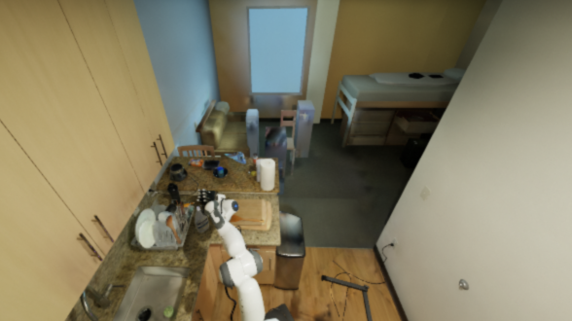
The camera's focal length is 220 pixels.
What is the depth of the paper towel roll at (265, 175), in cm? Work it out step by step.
Actual span ~ 30.7 cm
Endpoints: (265, 158), (265, 190)
Apparent span = 190 - 158 = 32 px
Distance from the camera = focal length * actual span / apparent span = 220 * 30.7 / 32 = 211.1 cm
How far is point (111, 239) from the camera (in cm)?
104.7
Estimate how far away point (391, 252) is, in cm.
220.8
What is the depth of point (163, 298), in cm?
157.9
